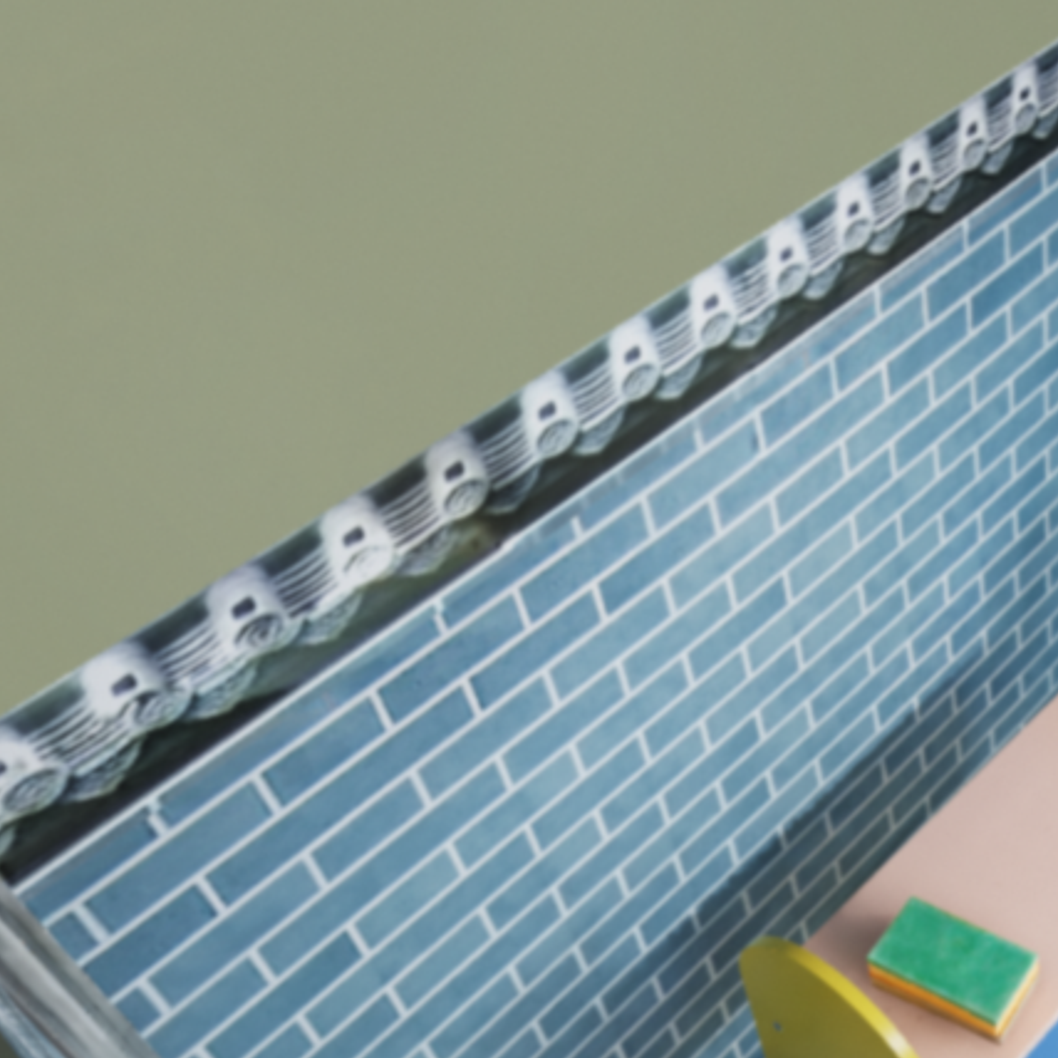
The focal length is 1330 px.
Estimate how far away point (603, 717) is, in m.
1.06
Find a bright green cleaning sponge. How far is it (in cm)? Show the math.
Pixel: (972, 970)
Endpoints: (887, 929), (1020, 997)
Size in the image = √((1020 - 887)² + (997 - 929)²) = 149 px
True size ≈ 11.6 cm
Distance = focal length × true size / size in the image = 1330 × 11.6 / 149 = 103.5 cm
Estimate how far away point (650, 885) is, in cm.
120.3
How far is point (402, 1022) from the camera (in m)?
1.03
